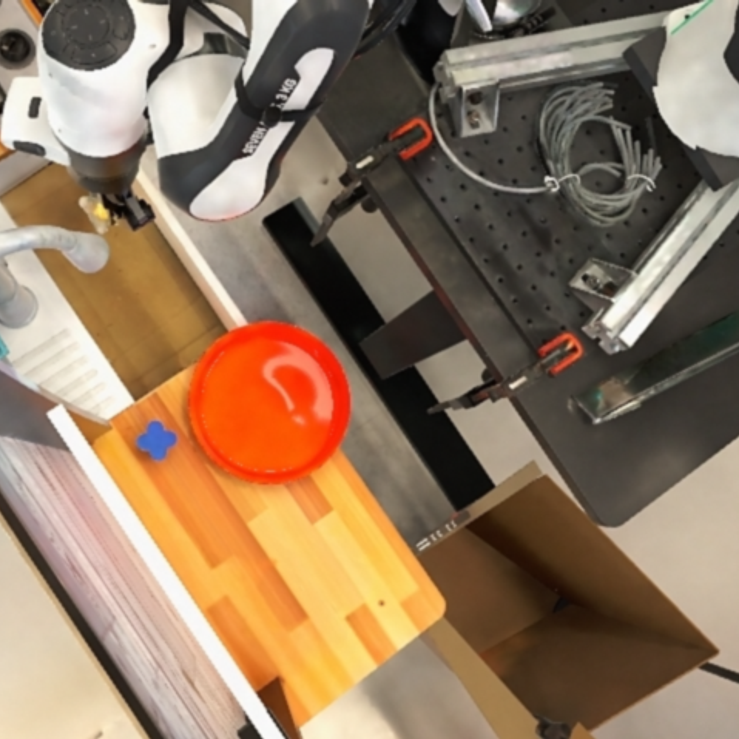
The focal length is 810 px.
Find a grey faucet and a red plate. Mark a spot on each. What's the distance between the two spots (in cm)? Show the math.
Grey faucet: at (43, 236), depth ~ 70.8 cm
Red plate: at (269, 377), depth ~ 92.3 cm
Offset across the image ~ 23.2 cm
Depth offset = 92.3 - 70.8 = 21.5 cm
Distance = sqrt(offset across the image**2 + depth offset**2) = sqrt(23.2**2 + 21.5**2) = 31.6 cm
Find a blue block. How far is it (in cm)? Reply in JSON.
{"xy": [161, 442], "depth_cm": 86.3}
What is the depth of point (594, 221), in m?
0.831
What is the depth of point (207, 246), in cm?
152.6
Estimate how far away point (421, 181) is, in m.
0.826
